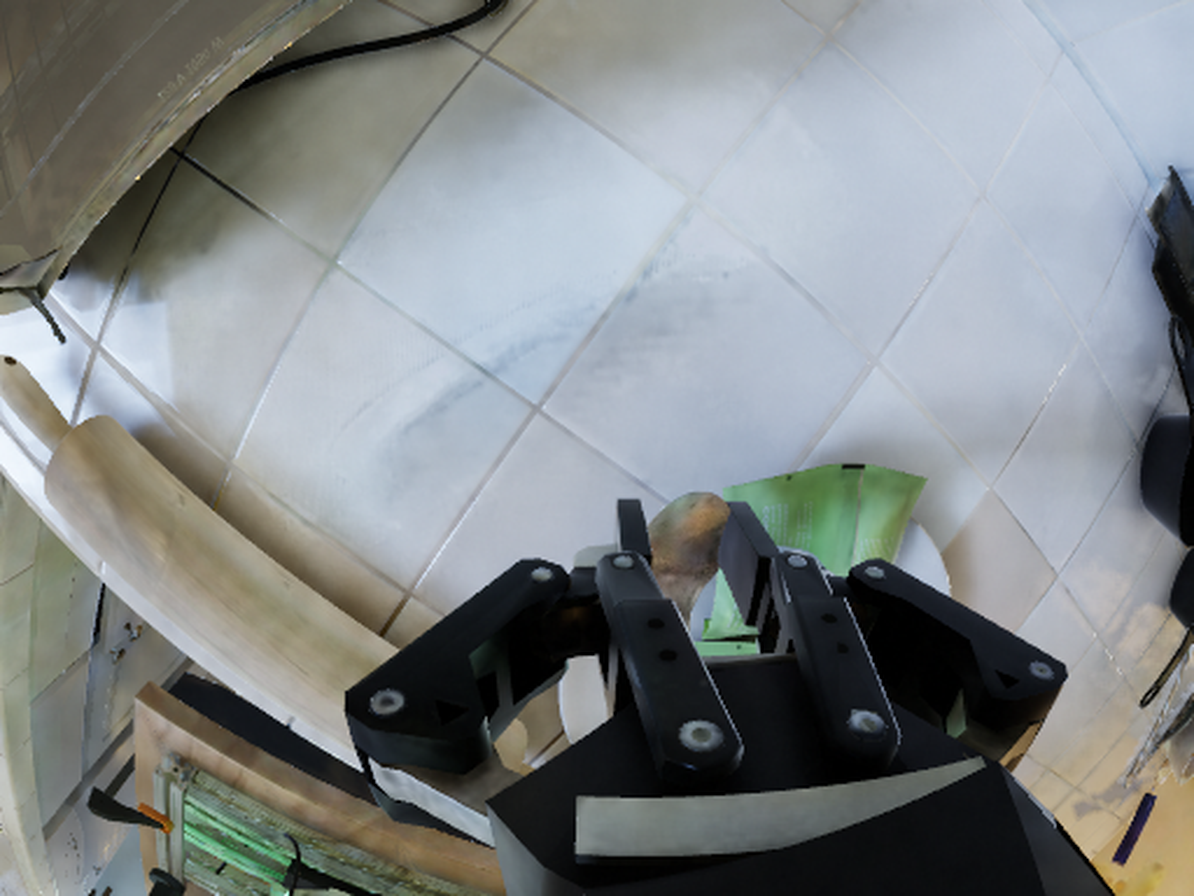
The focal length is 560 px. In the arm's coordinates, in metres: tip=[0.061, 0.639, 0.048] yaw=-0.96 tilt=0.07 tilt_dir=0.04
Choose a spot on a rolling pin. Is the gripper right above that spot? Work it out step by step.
Rolling pin: at (232, 605)
Spot straight below the gripper: (648, 460)
Offset right in the picture ≈ -0.181 m
Offset up in the picture ≈ -0.054 m
Picture right, in the arm's axes = (cos(yaw), sin(yaw)) = (cos(-0.96), sin(-0.96)) = (0.574, -0.819)
Picture up, in the arm's axes = (-sin(yaw), cos(yaw)) = (0.819, 0.574)
Move = offset right × picture right + offset up × picture up = -0.181 × (0.574, -0.819) + (-0.054) × (0.819, 0.574) = (-0.148, 0.117) m
Target = tip + move = (0.061, 0.639) + (-0.148, 0.117) = (-0.087, 0.756) m
Distance to move = √((-0.148)² + 0.117²) = 0.189 m
Lined up (within 0.02 m)? 0.189 ≥ 0.02, so no
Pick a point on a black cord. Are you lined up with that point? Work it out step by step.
Black cord: at (469, 22)
Spot straight below the gripper: (648, 460)
Offset right in the picture ≈ -0.084 m
Offset up in the picture ≈ 0.193 m
Picture right, in the arm's axes = (cos(yaw), sin(yaw)) = (cos(-0.96), sin(-0.96)) = (0.574, -0.819)
Picture up, in the arm's axes = (-sin(yaw), cos(yaw)) = (0.819, 0.574)
Move = offset right × picture right + offset up × picture up = -0.084 × (0.574, -0.819) + 0.193 × (0.819, 0.574) = (0.110, 0.180) m
Target = tip + move = (0.061, 0.639) + (0.110, 0.180) = (0.171, 0.819) m
Distance to move = √(0.110² + 0.180²) = 0.211 m
Lined up (within 0.02 m)? 0.211 ≥ 0.02, so no
